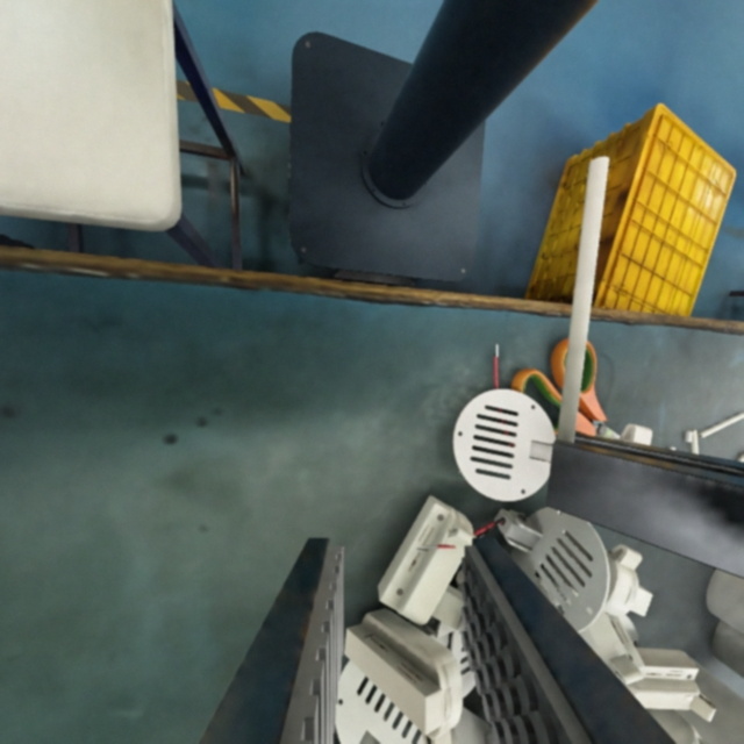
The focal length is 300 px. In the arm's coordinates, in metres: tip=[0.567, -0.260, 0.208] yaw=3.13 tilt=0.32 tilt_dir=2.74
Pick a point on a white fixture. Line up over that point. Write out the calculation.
White fixture: pixel (558, 535)
Spot straight below the gripper: (316, 416)
Error right in the image: about 0.178 m
Error up in the image: about -0.098 m
Image right, in the arm's axes = (cos(yaw), sin(yaw)) = (cos(3.13), sin(3.13)) = (-1.000, 0.012)
Image up, in the arm's axes = (-sin(yaw), cos(yaw)) = (-0.012, -1.000)
Move = error right * image right + error up * image up = 0.178 * (-1.000, 0.012) + (-0.098) * (-0.012, -1.000) = (-0.177, 0.100) m
Target = tip + move = (0.567, -0.260) + (-0.177, 0.100) = (0.390, -0.160) m
Distance to move = sqrt((-0.177)^2 + 0.100^2) = 0.203 m
Lined up before moving (within 0.02 m)? 0.203 >= 0.02, so no
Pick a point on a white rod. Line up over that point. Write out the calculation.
White rod: pixel (596, 200)
Spot straight below the gripper: (316, 416)
Error right in the image: about 0.079 m
Error up in the image: about 0.099 m
Image right, in the arm's axes = (cos(yaw), sin(yaw)) = (cos(3.13), sin(3.13)) = (-1.000, 0.012)
Image up, in the arm's axes = (-sin(yaw), cos(yaw)) = (-0.012, -1.000)
Move = error right * image right + error up * image up = 0.079 * (-1.000, 0.012) + 0.099 * (-0.012, -1.000) = (-0.080, -0.098) m
Target = tip + move = (0.567, -0.260) + (-0.080, -0.098) = (0.487, -0.358) m
Distance to move = sqrt((-0.080)^2 + (-0.098)^2) = 0.127 m
Lined up before moving (within 0.02 m)? 0.127 >= 0.02, so no
